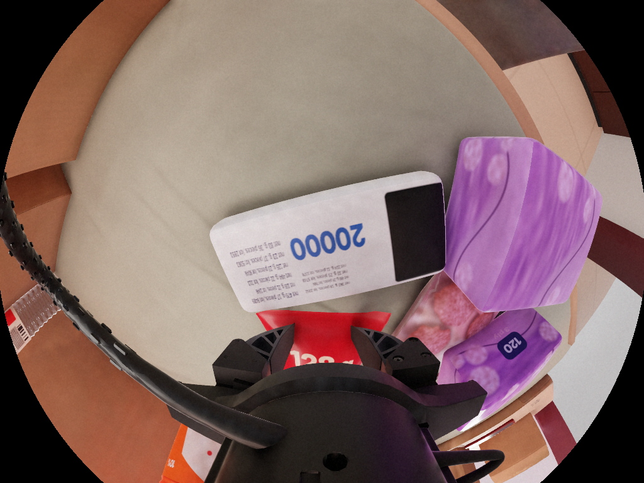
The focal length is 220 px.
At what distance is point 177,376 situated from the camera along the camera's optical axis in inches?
9.25

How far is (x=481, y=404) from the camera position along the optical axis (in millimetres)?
67

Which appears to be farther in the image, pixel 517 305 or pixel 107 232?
pixel 107 232

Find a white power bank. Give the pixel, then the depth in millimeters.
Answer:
(377, 221), 119 millimeters

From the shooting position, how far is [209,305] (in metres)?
0.178

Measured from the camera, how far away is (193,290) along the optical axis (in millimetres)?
172

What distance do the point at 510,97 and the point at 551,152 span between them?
0.094 meters

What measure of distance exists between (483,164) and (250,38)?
0.540 ft

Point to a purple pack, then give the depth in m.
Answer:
[495, 238], 0.088 m

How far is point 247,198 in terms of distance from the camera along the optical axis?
0.468 feet

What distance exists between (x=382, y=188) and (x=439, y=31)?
13.3 centimetres

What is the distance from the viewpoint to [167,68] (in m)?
0.103

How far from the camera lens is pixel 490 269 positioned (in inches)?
3.54

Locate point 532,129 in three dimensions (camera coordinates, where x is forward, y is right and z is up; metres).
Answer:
(0.114, 0.182, 0.097)

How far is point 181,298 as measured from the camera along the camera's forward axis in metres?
0.177

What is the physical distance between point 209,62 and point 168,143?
0.214 feet

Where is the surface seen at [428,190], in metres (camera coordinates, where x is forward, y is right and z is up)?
(0.112, 0.059, 0.028)

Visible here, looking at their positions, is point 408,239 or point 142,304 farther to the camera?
point 142,304

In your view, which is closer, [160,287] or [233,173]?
[233,173]
